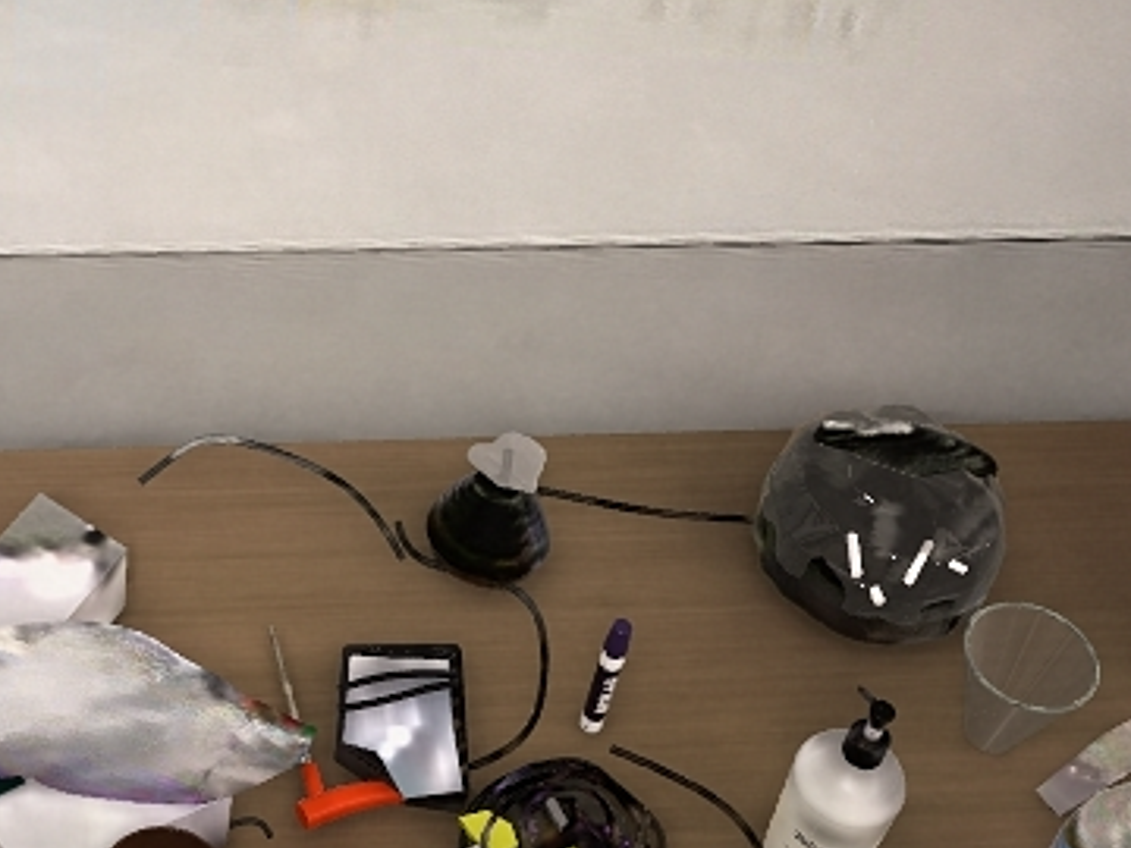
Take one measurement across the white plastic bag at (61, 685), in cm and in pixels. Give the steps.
Actual span ≈ 11.5 cm
Edges: (41, 784), (74, 622)
Span in pixels = √((74 - 41)² + (784 - 622)²) = 165 px
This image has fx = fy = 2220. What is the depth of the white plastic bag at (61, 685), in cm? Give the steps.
Distance = focal length × actual span / span in pixels = 2220 × 11.5 / 165 = 154.7 cm
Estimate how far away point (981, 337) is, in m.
1.887
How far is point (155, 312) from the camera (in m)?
1.758
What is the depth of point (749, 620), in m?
1.755
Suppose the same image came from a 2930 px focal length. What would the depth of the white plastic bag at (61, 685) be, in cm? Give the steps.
Distance = focal length × actual span / span in pixels = 2930 × 11.5 / 165 = 204.2 cm
